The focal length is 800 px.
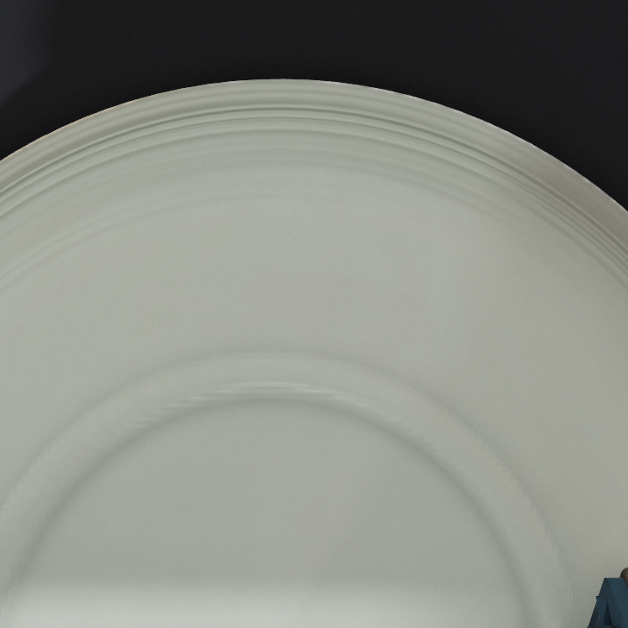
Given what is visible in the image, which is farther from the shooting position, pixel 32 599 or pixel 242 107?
pixel 242 107

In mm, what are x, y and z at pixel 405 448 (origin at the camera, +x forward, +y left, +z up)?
(111, -13, -19)

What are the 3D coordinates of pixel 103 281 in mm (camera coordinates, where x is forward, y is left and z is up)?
(122, 32, 5)

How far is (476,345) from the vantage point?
0.119 meters

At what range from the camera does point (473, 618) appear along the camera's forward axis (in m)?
0.108

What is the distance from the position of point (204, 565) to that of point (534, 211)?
8.5 centimetres

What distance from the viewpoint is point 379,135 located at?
153 mm

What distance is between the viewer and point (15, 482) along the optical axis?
110 millimetres

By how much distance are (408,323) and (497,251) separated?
0.024m

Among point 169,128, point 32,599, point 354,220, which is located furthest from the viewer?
point 169,128

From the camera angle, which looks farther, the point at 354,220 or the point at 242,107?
the point at 242,107

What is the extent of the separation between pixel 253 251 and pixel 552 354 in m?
0.048

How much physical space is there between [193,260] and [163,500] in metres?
0.036

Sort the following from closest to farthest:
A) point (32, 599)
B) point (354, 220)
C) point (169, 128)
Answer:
point (32, 599), point (354, 220), point (169, 128)

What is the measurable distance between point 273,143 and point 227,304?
0.133ft

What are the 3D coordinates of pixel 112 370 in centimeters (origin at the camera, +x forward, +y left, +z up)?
(11.4, 2.9, -0.8)

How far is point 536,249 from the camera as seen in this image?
0.136 meters

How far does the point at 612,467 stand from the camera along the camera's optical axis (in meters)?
0.118

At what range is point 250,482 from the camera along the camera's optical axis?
110 mm

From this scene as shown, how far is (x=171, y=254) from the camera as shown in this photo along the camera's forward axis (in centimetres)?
12.3

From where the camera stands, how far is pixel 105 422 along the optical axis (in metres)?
0.108

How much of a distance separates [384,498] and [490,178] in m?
0.069

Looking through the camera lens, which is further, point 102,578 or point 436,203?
point 436,203
